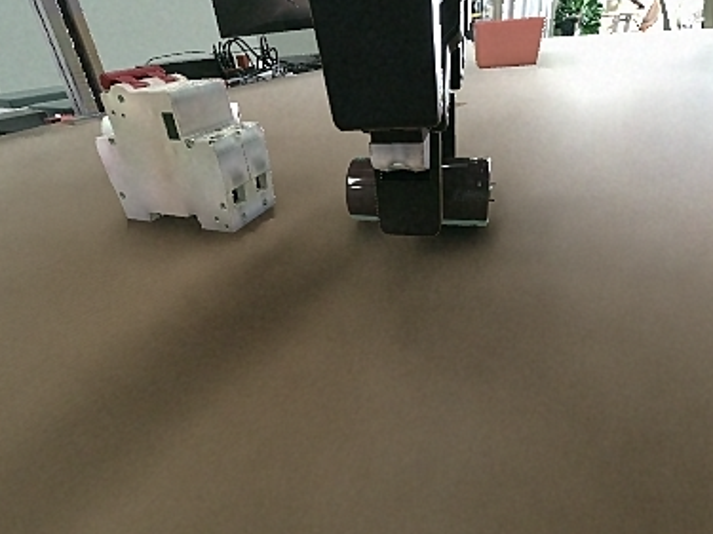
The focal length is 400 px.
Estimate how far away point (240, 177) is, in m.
0.19
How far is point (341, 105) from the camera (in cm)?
9.8
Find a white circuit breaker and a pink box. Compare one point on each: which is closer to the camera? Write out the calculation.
White circuit breaker: at (175, 135), depth: about 17.5 cm
Pink box: at (510, 33), depth: about 64.1 cm
Depths: 17.5 < 64.1
Closer: white circuit breaker
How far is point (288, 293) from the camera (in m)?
0.14
